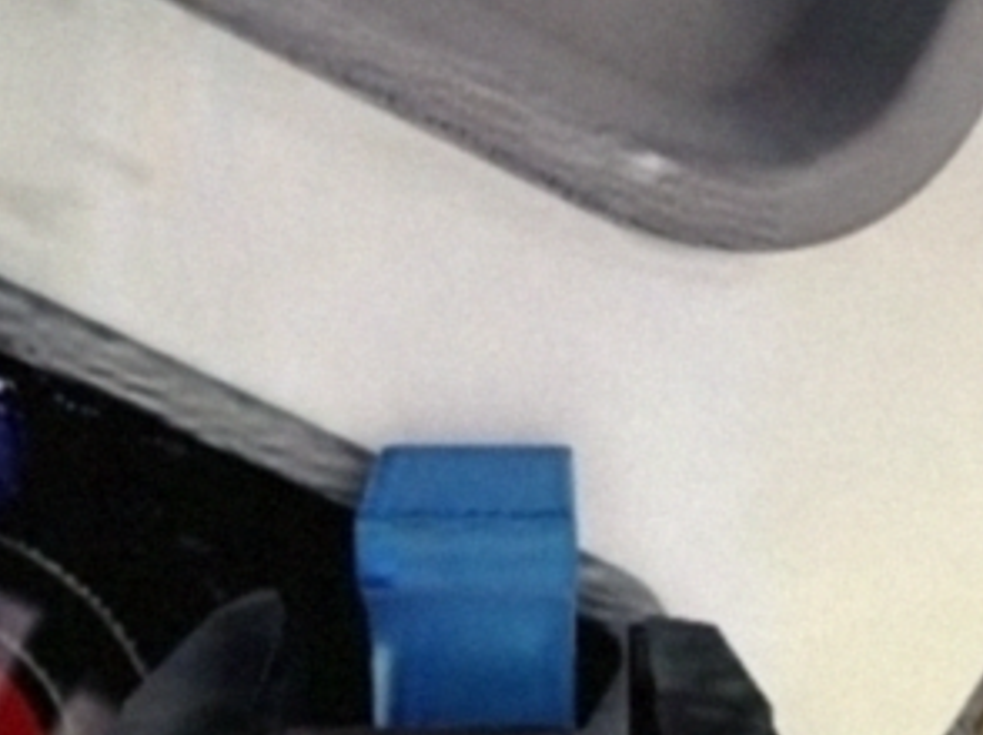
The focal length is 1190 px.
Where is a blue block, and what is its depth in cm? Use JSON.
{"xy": [503, 599], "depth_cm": 16.1}
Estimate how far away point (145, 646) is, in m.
0.19
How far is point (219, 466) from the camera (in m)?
0.18
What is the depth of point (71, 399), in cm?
18.2
